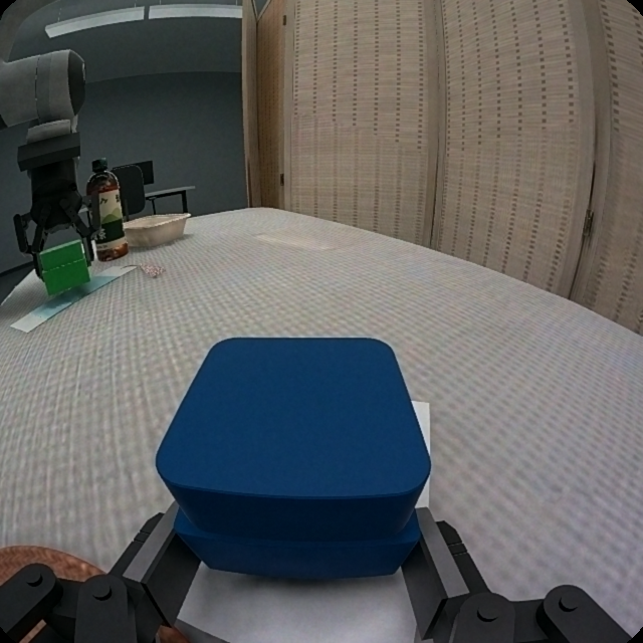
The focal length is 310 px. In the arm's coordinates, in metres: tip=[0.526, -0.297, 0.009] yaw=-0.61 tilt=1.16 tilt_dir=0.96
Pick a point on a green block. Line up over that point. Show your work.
Green block: at (61, 268)
Where the gripper would land: (303, 557)
Gap right in the picture ≈ -0.317 m
Gap up in the picture ≈ 0.242 m
Picture right, in the arm's axes = (cos(yaw), sin(yaw)) = (cos(-0.61), sin(-0.61)) = (0.820, -0.573)
Picture up, in the arm's axes = (-sin(yaw), cos(yaw)) = (0.573, 0.820)
Move = gap right × picture right + gap up × picture up = -0.317 × (0.820, -0.573) + 0.242 × (0.573, 0.820) = (-0.121, 0.380) m
New position = tip + move = (0.526, -0.297) + (-0.121, 0.380) = (0.405, 0.083) m
Length of the move = √((-0.121)² + 0.380²) = 0.399 m
Lined up to begin with (within 0.02 m)? 0.399 ≥ 0.02, so no
